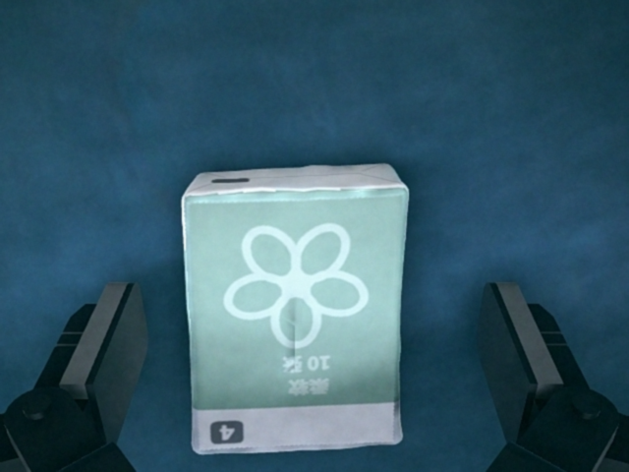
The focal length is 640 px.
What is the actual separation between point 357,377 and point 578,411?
2.27 inches

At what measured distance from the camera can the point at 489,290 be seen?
15.4 cm

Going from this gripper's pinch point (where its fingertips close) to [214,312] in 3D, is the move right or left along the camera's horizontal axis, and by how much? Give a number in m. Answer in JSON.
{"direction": "left", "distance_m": 0.023}

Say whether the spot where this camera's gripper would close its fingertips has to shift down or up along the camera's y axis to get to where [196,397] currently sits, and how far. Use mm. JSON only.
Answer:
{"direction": "down", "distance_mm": 25}

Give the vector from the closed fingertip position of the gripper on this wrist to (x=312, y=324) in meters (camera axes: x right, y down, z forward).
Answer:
(0.000, 0.005, -0.013)

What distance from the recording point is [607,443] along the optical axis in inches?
4.41

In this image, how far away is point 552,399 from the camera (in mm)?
120

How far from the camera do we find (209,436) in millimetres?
165

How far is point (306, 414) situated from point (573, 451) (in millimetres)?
71

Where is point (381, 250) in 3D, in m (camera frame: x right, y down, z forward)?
(0.016, 0.003, 0.149)

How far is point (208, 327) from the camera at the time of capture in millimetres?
155

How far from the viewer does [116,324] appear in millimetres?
141

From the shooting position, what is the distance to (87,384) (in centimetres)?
12.5

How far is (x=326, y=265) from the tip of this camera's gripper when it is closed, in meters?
0.021

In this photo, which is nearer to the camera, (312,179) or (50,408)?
(50,408)

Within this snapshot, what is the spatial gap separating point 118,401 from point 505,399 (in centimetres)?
8.5

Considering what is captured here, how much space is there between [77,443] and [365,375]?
73mm

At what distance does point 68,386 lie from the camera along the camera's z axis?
0.125 metres

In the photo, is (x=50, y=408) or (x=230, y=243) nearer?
(x=50, y=408)

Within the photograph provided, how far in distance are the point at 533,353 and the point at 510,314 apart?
13 mm

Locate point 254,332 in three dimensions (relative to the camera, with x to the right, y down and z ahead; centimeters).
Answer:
(-1.5, 2.3, 15.5)

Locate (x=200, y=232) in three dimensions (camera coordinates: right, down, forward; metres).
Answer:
(-0.026, -0.001, 0.147)

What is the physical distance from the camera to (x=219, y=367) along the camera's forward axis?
0.519 feet

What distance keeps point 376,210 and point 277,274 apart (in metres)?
0.027
